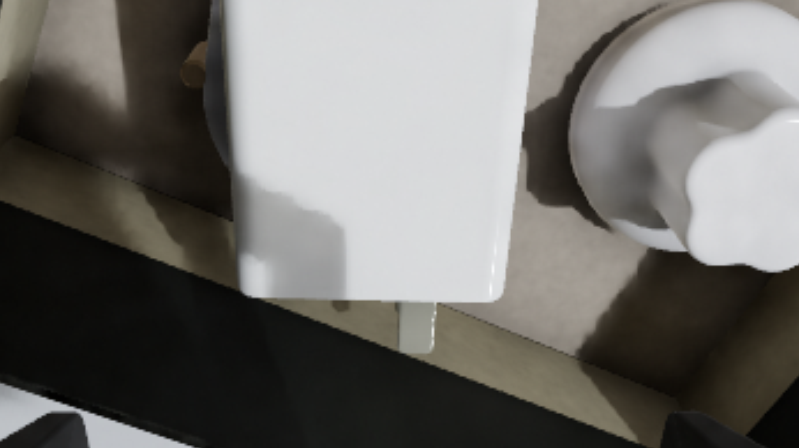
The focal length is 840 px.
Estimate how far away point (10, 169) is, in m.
0.157
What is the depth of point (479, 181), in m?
0.124
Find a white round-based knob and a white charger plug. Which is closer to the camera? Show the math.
White round-based knob: at (723, 107), depth ≈ 13.9 cm
White charger plug: at (372, 65), depth ≈ 11.6 cm
Comparison: 11.6 < 13.9
Answer: white charger plug
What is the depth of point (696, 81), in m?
0.147
